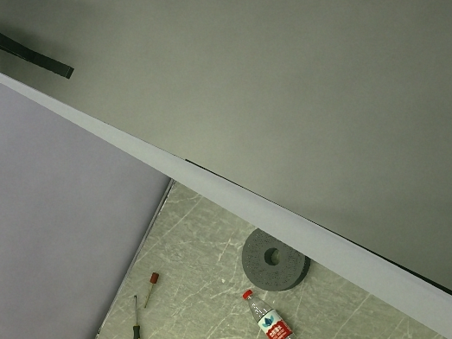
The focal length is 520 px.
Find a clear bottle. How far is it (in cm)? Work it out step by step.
Location: (264, 311)
Edge pixels: (260, 327), (277, 313)
Apparent size = √((277 − 260)² + (327 − 313)²) = 22 px
Real size ≈ 6.4 cm
Depth = focal length × real size / apparent size = 520 × 6.4 / 22 = 151.3 cm
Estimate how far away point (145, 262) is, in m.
1.747
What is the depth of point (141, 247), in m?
1.778
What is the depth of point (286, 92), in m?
2.548
